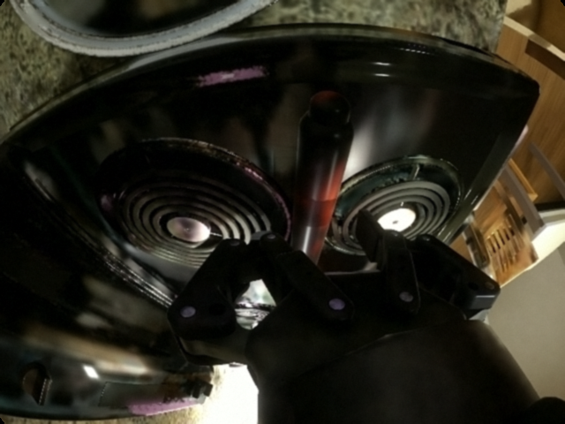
**Which is further into the scene, pixel (x=111, y=338) or pixel (x=202, y=123)?**
Pixel (x=111, y=338)

**From where this photo was taken, how far away is pixel (x=508, y=108)?**
13.0 centimeters

**For this image, determine the depth of pixel (x=281, y=145).**
17.6 centimeters

**Check which of pixel (x=430, y=298) and pixel (x=449, y=285) is farther from the camera.**
Pixel (x=449, y=285)

**Compute the depth of pixel (x=406, y=324) in camera coordinates.**
6.7 centimeters

